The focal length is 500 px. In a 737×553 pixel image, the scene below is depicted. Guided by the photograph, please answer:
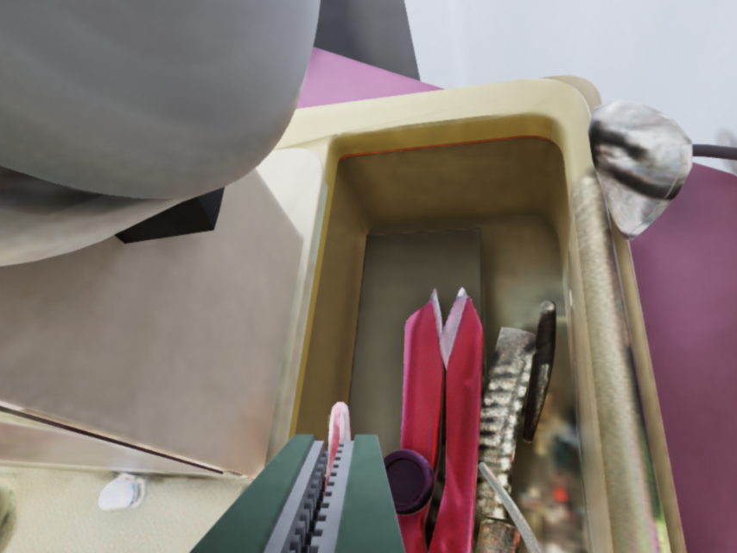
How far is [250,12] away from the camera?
51mm

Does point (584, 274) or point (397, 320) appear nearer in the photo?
point (584, 274)

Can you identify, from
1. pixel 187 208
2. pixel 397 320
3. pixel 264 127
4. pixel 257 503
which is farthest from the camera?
pixel 397 320

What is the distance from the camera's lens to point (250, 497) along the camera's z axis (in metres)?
0.072

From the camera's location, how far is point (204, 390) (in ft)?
0.406

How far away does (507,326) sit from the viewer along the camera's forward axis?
0.225m

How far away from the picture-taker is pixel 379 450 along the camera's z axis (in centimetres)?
9.4

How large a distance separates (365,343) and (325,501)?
145mm

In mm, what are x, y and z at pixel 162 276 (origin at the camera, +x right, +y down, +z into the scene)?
(-45, 0, 111)

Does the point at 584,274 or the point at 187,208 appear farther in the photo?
the point at 584,274

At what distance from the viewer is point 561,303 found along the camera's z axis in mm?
224

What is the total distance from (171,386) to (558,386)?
0.157 metres

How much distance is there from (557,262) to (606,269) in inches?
3.24

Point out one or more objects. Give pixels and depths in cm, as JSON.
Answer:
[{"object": "red thread snips", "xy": [416, 427], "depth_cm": 18.5}]

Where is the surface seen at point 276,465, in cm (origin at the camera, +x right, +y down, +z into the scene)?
(-1.6, 3.2, 8.6)

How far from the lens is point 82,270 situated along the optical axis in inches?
3.55

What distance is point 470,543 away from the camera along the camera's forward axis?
162mm

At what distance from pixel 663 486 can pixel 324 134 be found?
172 mm
